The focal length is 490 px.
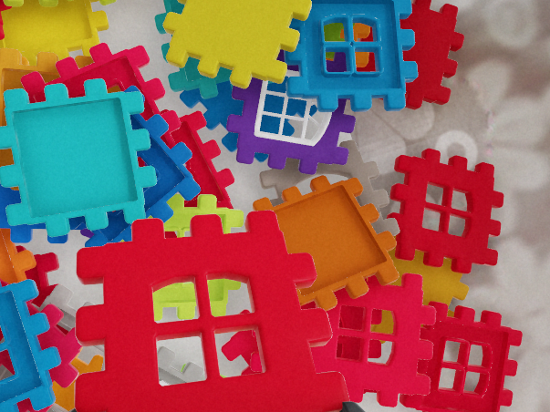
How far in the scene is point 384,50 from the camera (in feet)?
0.699

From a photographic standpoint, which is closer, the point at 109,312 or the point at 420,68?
the point at 109,312

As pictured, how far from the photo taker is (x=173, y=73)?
8.58 inches

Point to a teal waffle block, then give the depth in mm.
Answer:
(97, 135), 180 mm

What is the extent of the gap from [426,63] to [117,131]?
0.504 ft

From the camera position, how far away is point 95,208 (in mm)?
178

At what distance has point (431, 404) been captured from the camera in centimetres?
23.4

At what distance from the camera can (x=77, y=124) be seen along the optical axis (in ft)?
0.586

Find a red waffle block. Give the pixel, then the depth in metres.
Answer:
(287, 329), 0.109 metres

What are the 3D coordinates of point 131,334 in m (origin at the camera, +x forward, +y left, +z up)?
(0.101, 0.030, -0.027)

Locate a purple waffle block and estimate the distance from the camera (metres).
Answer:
(297, 149), 0.218 metres

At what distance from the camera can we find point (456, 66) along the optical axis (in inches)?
9.81

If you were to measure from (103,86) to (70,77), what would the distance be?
0.018 m

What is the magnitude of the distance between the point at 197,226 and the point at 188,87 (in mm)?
117

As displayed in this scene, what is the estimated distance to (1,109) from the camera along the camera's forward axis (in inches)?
7.28

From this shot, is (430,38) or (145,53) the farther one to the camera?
(430,38)

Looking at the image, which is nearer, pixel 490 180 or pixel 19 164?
pixel 19 164

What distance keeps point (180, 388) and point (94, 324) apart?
2.3cm

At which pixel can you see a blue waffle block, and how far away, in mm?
(361,84), 209 mm

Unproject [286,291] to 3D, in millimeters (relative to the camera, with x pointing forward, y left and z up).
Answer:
(114, -2, -20)

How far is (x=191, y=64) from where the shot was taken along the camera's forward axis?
22.2 centimetres
